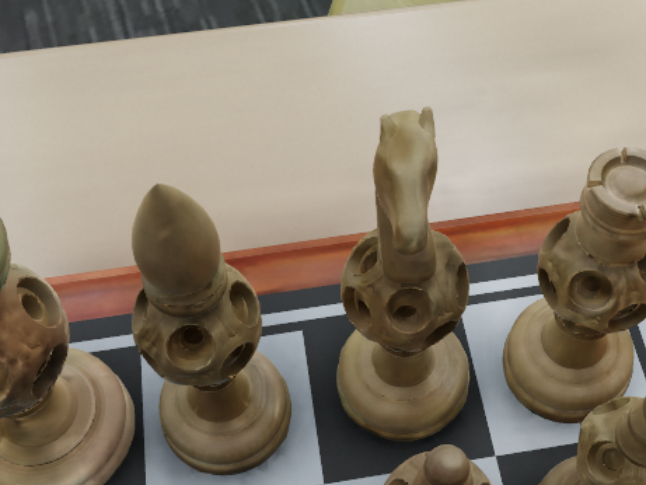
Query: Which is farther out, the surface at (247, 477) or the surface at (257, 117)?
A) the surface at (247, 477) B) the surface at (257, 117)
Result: B) the surface at (257, 117)
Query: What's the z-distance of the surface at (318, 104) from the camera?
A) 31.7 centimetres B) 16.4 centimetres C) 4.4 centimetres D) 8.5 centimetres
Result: A) 31.7 centimetres
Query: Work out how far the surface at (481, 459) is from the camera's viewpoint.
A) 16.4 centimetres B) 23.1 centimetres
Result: B) 23.1 centimetres
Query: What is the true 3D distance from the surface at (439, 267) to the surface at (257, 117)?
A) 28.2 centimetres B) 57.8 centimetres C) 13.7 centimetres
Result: C) 13.7 centimetres
